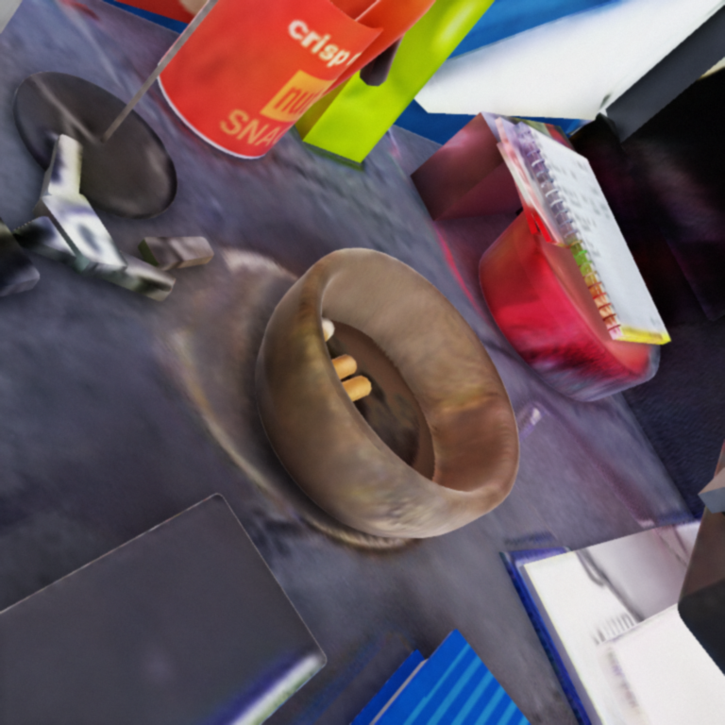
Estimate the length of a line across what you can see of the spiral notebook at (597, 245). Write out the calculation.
Physical size ≈ 13.4 cm
Edge pixels: (546, 135), (643, 342)
Size in the image = sqrt((643 - 546)^2 + (342 - 135)^2) = 229 px
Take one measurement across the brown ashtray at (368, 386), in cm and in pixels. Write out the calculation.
Physical size ≈ 10.2 cm
Edge pixels: (293, 285), (470, 521)
Size in the image = sqrt((470 - 293)^2 + (521 - 285)^2) = 295 px
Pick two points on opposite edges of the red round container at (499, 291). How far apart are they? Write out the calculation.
Physical size ≈ 10.8 cm
Edge pixels: (488, 249), (599, 399)
Size in the image = sqrt((599 - 488)^2 + (399 - 249)^2) = 187 px
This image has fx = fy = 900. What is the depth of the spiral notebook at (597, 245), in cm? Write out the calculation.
Distance = focal length * physical size / size in the image = 900 * 13.4 / 229 = 52.7 cm
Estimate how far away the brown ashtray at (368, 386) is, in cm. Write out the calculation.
Distance = focal length * physical size / size in the image = 900 * 10.2 / 295 = 31.1 cm
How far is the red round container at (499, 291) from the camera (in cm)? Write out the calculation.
Distance = focal length * physical size / size in the image = 900 * 10.8 / 187 = 52.0 cm
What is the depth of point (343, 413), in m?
0.284
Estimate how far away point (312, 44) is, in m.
0.364
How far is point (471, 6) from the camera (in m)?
0.446
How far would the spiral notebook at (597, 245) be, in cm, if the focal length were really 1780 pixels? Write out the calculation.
Distance = focal length * physical size / size in the image = 1780 * 13.4 / 229 = 104.2 cm
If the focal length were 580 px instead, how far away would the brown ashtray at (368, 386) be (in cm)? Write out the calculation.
Distance = focal length * physical size / size in the image = 580 * 10.2 / 295 = 20.1 cm
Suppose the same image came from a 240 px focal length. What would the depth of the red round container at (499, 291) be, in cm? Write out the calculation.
Distance = focal length * physical size / size in the image = 240 * 10.8 / 187 = 13.9 cm
